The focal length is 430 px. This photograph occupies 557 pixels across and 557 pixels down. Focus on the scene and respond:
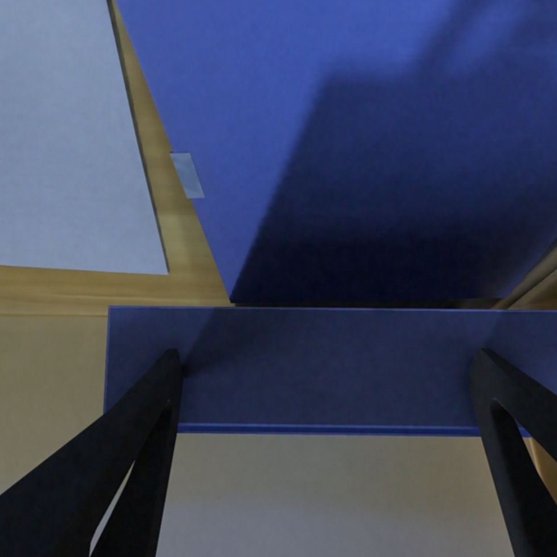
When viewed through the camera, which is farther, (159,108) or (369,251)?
(369,251)

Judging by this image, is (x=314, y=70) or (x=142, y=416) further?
(x=314, y=70)

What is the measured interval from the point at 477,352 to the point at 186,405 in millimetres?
91

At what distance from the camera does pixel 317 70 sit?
7.26 inches

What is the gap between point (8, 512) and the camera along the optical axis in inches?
2.76

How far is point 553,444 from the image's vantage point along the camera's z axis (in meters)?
0.095

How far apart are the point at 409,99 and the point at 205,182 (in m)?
0.116

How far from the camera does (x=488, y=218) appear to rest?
26.9 centimetres

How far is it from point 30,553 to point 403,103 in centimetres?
20.4

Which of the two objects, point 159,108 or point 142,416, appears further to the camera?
point 159,108

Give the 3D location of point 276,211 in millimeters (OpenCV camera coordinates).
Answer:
(-1, -41, 268)

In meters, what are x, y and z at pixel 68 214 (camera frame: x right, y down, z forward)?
(-0.150, -0.046, 0.310)

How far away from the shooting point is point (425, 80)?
0.187 metres

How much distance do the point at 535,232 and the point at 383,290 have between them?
116 mm

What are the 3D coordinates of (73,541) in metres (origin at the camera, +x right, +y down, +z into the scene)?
(-0.033, 0.042, 0.070)

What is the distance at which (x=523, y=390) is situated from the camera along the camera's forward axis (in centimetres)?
10.5

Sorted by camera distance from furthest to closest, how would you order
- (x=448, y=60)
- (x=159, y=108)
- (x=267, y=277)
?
(x=267, y=277) > (x=159, y=108) > (x=448, y=60)

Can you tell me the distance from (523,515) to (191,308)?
0.351 feet

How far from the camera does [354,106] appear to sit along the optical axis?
20.0 centimetres

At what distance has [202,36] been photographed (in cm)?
17.2

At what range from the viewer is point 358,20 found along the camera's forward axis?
0.543 ft

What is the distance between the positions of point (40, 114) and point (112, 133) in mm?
37

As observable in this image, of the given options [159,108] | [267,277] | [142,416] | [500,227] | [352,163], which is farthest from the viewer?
[267,277]
